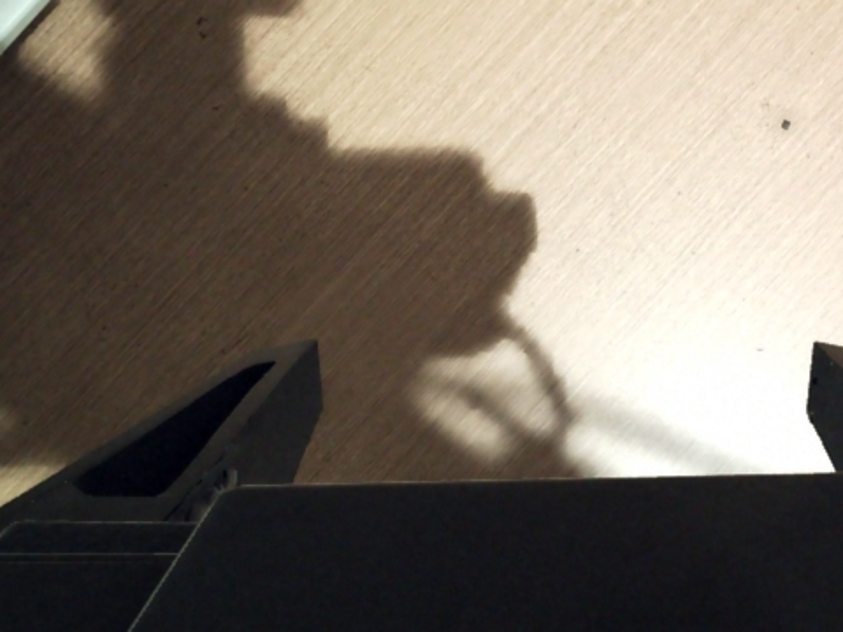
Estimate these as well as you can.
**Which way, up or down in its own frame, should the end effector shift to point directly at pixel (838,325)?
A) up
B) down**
B

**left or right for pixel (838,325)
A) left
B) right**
B

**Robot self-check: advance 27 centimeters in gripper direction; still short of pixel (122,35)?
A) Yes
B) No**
B

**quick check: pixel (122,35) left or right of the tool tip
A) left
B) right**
A

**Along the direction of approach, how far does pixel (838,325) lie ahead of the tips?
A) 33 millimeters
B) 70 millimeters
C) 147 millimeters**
C

